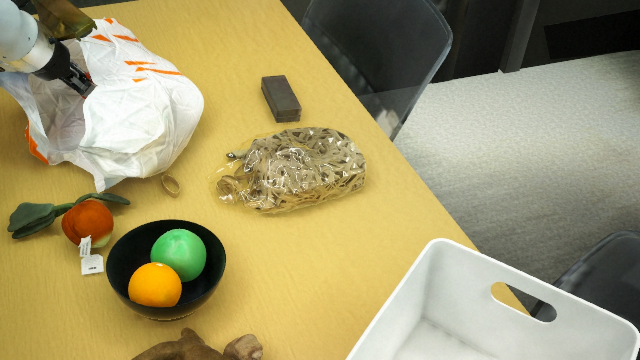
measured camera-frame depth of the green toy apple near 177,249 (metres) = 1.03
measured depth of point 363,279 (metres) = 1.11
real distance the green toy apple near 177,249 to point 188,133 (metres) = 0.32
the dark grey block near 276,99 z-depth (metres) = 1.40
